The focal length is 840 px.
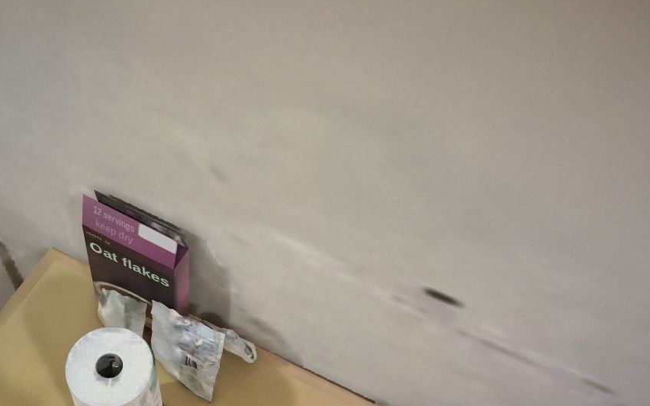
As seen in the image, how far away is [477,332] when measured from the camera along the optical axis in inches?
53.37

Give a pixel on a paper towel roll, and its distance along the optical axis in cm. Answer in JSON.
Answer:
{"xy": [101, 404], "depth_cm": 128.0}

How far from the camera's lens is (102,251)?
1507 millimetres

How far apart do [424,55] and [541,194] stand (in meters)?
0.24

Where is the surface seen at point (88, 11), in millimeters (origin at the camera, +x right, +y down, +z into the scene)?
(-323, -262, 1148)

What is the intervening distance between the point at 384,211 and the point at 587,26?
44.2cm

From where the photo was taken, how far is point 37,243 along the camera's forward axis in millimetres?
1778

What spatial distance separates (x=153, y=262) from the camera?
145.1 centimetres

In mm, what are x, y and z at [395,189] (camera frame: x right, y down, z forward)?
(98, -18, 1171)

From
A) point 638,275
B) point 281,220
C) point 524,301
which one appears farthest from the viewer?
point 281,220

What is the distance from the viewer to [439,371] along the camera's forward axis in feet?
4.91

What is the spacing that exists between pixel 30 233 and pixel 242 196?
0.64 metres

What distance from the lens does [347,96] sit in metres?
1.07

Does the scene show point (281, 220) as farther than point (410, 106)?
Yes

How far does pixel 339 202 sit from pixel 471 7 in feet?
1.39

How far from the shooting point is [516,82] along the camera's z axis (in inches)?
37.35

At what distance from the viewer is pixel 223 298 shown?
1623mm

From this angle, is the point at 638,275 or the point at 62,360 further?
the point at 62,360

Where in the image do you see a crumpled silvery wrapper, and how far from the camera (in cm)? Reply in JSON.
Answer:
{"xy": [195, 359], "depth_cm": 155.0}
